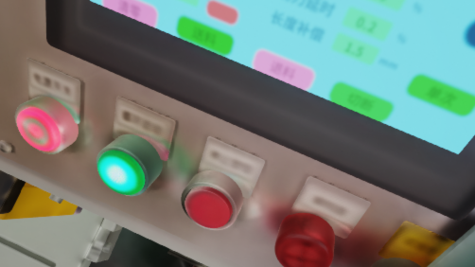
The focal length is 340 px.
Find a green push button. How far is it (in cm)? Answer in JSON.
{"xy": [122, 174], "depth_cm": 17.0}
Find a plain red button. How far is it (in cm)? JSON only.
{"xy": [219, 208], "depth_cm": 16.8}
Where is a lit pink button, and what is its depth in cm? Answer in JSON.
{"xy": [47, 134], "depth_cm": 17.7}
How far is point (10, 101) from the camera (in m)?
0.19
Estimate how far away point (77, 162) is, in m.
0.20
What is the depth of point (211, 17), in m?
0.13
